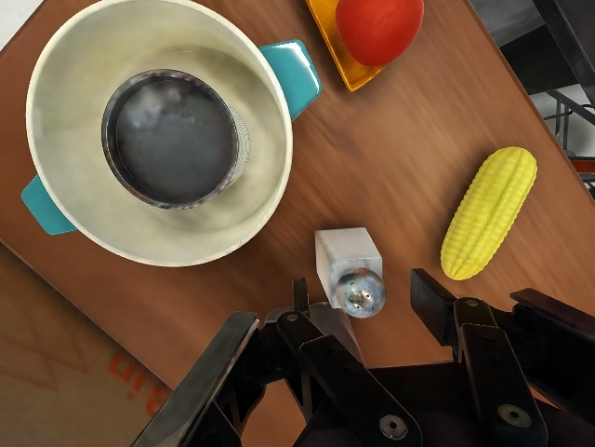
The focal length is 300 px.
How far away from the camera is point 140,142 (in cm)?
15.2

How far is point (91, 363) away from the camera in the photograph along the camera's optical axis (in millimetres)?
221

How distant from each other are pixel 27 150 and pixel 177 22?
0.463 ft

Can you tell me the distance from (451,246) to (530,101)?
0.360 feet

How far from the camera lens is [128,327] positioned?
0.24 m

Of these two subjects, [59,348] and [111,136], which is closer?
[111,136]

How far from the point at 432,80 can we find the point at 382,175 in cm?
6.7

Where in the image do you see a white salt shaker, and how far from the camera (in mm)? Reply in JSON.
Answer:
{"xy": [353, 291], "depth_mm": 147}

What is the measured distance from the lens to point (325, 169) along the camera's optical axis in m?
0.21

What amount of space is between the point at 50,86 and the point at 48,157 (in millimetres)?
34

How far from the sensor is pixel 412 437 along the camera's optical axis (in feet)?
0.20

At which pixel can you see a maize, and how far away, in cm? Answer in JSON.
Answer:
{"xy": [509, 193], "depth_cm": 18.3}

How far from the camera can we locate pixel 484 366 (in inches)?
3.10

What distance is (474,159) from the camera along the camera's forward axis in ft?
0.69

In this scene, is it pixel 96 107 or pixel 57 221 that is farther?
pixel 96 107

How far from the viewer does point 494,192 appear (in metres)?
0.19

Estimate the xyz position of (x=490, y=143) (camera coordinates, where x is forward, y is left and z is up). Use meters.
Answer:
(0.207, -0.132, 0.054)

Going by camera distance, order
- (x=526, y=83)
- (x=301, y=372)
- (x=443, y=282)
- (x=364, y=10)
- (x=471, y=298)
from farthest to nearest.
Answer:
(x=526, y=83) → (x=443, y=282) → (x=364, y=10) → (x=471, y=298) → (x=301, y=372)

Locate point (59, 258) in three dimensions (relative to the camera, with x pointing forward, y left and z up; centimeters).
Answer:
(22.2, 17.4, -2.5)
